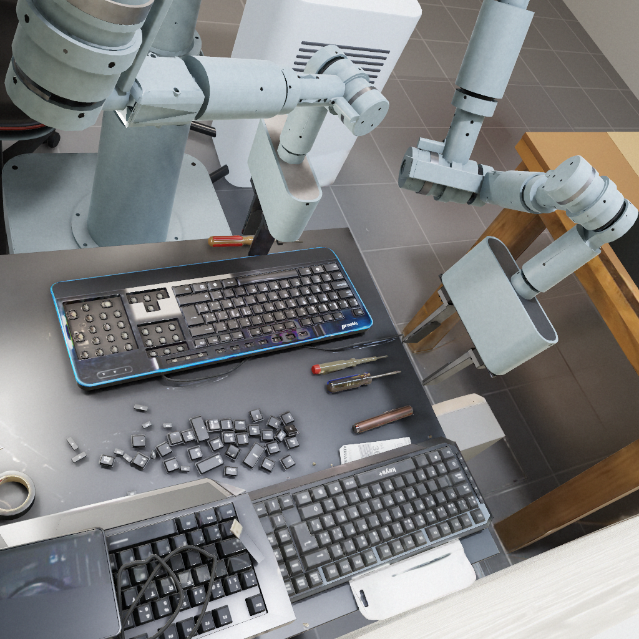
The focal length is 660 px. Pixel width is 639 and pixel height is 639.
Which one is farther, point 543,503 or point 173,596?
point 543,503

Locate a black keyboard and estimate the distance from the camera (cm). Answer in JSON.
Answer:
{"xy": [324, 537], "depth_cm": 82.9}

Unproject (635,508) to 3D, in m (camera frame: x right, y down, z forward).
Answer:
(1.003, 0.599, 2.087)

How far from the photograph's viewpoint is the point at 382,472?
90.8 centimetres

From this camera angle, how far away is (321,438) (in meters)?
0.927

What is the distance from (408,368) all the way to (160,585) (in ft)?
1.707

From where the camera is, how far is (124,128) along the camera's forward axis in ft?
3.968

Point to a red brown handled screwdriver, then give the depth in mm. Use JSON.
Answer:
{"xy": [211, 242], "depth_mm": 1025}

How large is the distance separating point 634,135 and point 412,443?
1.140 meters

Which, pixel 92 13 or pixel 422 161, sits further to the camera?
pixel 422 161

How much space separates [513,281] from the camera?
80.1 centimetres

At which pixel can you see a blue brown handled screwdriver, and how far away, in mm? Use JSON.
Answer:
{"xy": [338, 382], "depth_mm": 963}

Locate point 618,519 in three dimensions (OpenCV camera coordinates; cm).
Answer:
(92.6, 62.1, 204.0)

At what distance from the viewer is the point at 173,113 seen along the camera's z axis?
0.541 meters

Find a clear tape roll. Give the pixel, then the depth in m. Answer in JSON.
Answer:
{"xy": [3, 478], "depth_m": 0.743}

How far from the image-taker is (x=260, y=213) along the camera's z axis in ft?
3.129

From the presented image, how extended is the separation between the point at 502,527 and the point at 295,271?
116.9 centimetres

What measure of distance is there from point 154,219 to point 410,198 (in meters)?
1.308

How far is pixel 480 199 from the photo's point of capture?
1.002 m

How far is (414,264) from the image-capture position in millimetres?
2316

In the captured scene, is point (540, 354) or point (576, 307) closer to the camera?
point (540, 354)
